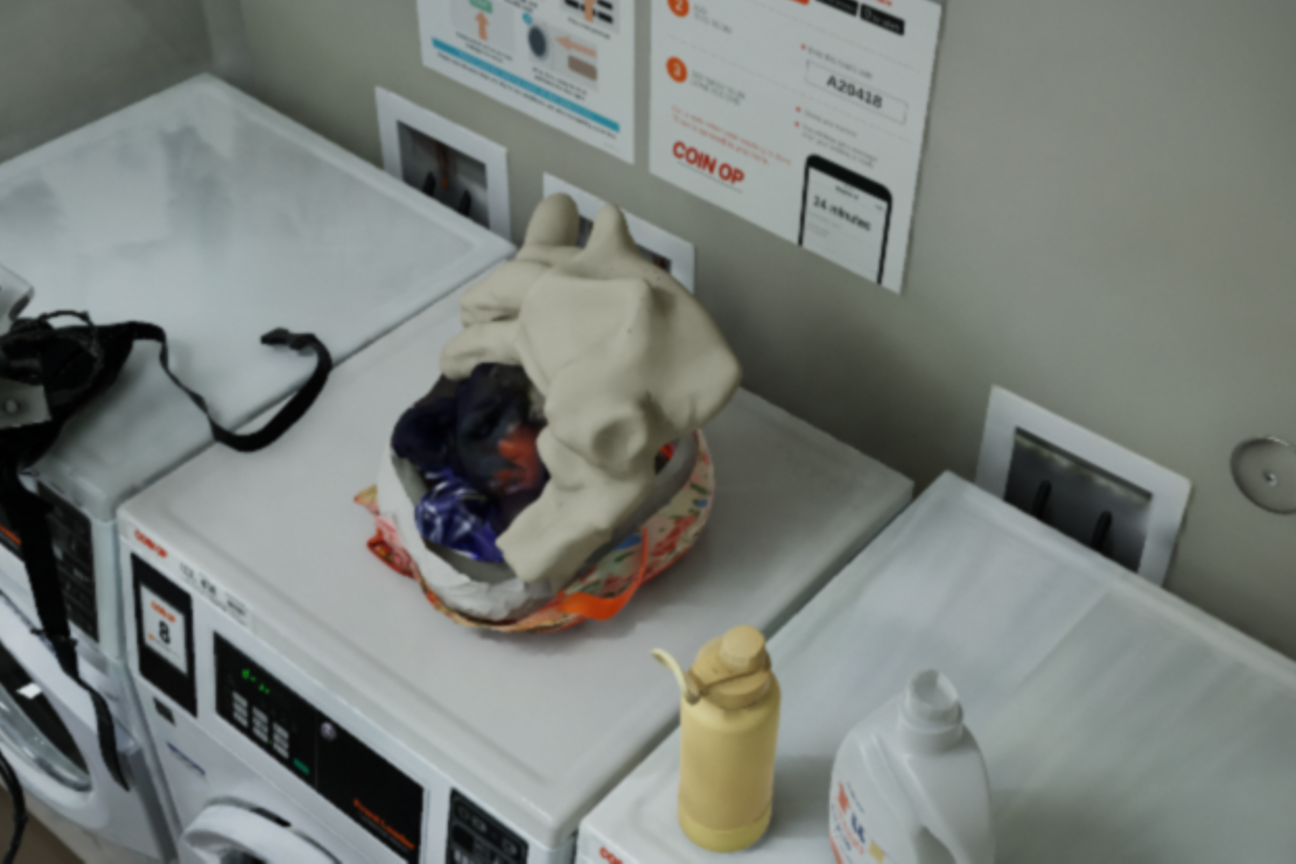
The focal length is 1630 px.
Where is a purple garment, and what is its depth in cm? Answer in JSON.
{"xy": [459, 510], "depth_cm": 172.3}
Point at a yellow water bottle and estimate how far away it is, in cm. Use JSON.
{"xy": [714, 707], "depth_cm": 146.4}
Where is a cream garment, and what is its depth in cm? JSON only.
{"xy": [585, 353], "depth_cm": 161.2}
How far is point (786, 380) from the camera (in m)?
2.297
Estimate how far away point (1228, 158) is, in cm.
168.9
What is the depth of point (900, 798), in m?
1.415
